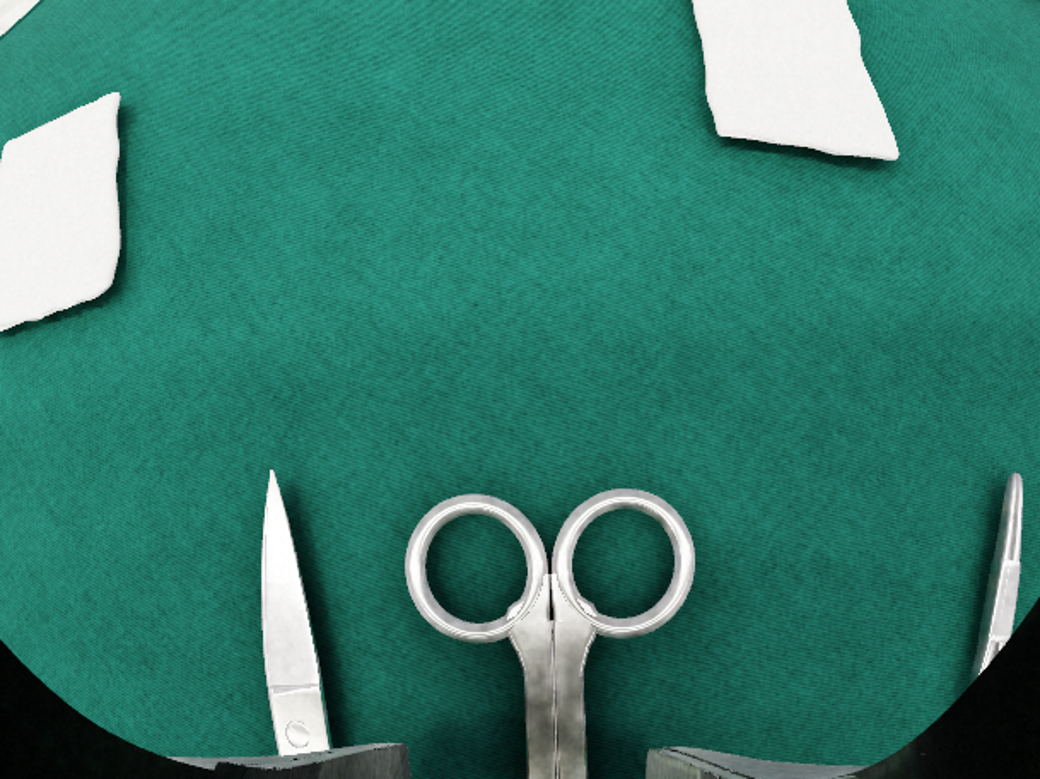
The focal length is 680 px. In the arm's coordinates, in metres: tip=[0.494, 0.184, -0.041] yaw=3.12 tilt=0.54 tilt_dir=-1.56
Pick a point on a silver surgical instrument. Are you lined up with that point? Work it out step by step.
Silver surgical instrument: at (547, 689)
Going straight down, the gripper lands at: (527, 730)
Offset right in the picture ≈ 0.003 m
Offset up in the picture ≈ 0.008 m
Picture right, in the arm's axes = (cos(yaw), sin(yaw)) = (cos(3.12), sin(3.12)) = (-1.000, 0.022)
Picture up, in the arm's axes = (-sin(yaw), cos(yaw)) = (-0.022, -1.000)
Move = offset right × picture right + offset up × picture up = 0.003 × (-1.000, 0.022) + 0.008 × (-0.022, -1.000) = (-0.003, -0.008) m
Target = tip + move = (0.494, 0.184) + (-0.003, -0.008) = (0.491, 0.176) m
Distance to move = √((-0.003)² + (-0.008)²) = 0.009 m
Lined up (within 0.02 m)? 0.009 < 0.02, so yes
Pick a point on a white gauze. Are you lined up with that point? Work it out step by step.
White gauze: at (33, 245)
Going straight down, the gripper lands at: (527, 730)
Offset right in the picture ≈ -0.140 m
Offset up in the picture ≈ 0.108 m
Picture right, in the arm's axes = (cos(yaw), sin(yaw)) = (cos(3.12), sin(3.12)) = (-1.000, 0.022)
Picture up, in the arm's axes = (-sin(yaw), cos(yaw)) = (-0.022, -1.000)
Move = offset right × picture right + offset up × picture up = -0.140 × (-1.000, 0.022) + 0.108 × (-0.022, -1.000) = (0.138, -0.111) m
Target = tip + move = (0.494, 0.184) + (0.138, -0.111) = (0.632, 0.073) m
Distance to move = √(0.138² + (-0.111)²) = 0.177 m
Lined up (within 0.02 m)? 0.177 ≥ 0.02, so no
